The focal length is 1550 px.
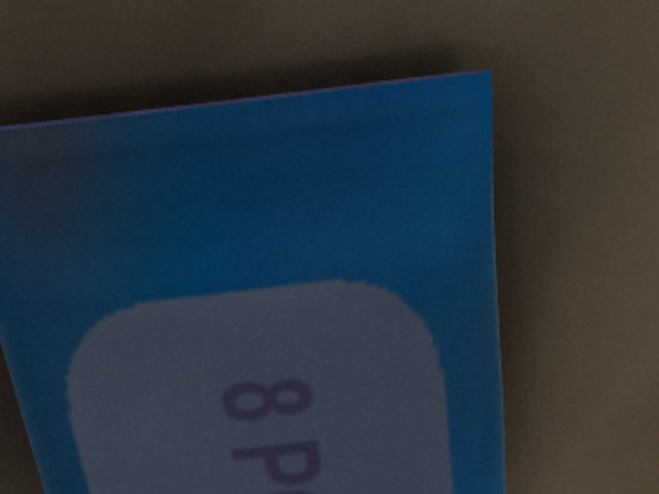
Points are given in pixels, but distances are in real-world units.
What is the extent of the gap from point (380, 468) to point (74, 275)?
0.041 meters

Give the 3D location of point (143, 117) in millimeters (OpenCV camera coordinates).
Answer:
(-18, -12, 148)

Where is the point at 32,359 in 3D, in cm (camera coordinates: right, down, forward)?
(-2.9, 1.1, 15.4)

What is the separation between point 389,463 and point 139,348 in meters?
0.031

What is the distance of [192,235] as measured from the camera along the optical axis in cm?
14.9

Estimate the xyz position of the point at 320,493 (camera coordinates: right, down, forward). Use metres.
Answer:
(-0.001, 0.026, 0.168)

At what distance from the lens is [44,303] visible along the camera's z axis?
5.89 inches

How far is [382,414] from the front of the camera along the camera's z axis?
0.162 m

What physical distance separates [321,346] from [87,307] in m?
0.024

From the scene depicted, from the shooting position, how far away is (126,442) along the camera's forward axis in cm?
16.2

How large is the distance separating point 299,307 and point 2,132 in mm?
33

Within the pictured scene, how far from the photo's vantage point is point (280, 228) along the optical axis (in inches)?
5.84

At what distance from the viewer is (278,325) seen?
0.502ft

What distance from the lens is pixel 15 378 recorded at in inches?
6.23

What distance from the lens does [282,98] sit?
0.484 feet

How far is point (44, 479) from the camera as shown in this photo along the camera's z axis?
16.8cm
